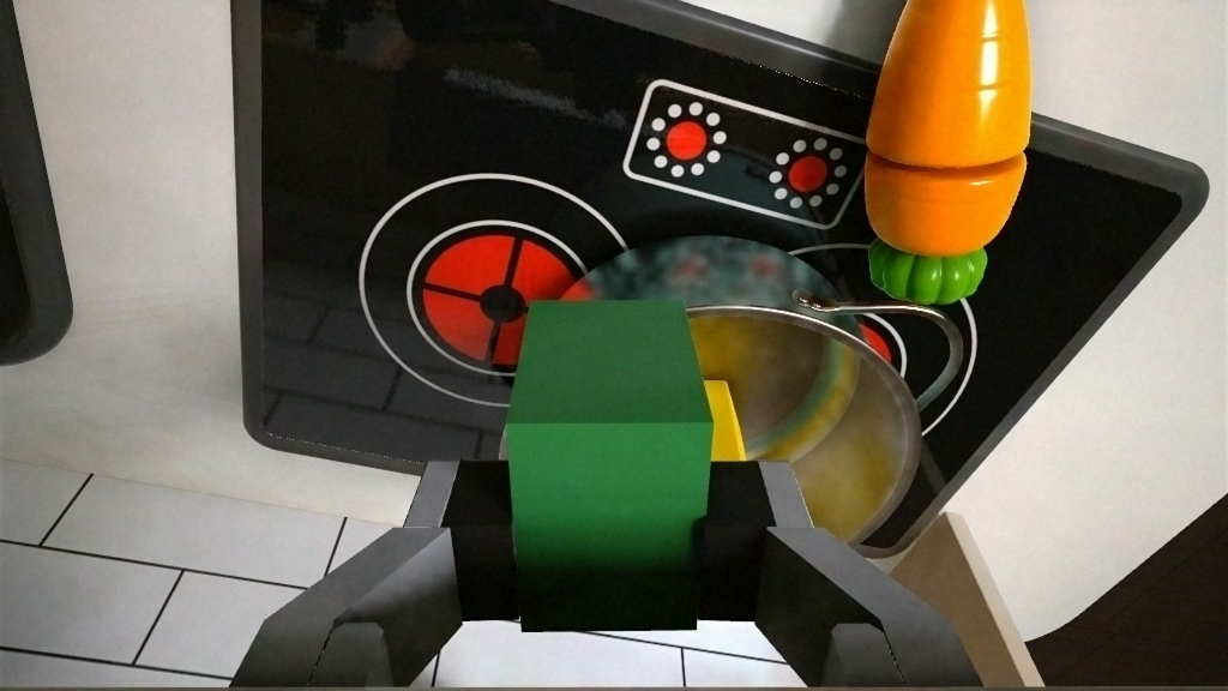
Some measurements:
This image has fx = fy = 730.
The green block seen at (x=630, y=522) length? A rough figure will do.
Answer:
I'd guess 5 cm.
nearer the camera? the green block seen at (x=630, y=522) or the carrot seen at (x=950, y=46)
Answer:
The green block, it seems.
